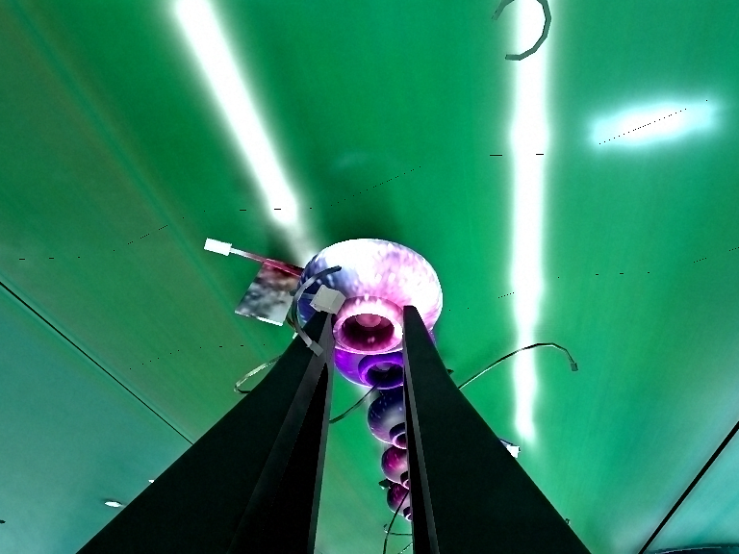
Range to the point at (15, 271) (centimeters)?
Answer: The point at (15, 271) sits about 14.4 cm away.
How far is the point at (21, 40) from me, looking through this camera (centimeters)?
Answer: Approximately 9.8 cm.
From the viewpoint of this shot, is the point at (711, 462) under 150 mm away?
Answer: No.
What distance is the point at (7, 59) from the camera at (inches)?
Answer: About 4.0 in.
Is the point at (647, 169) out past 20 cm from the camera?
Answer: No.
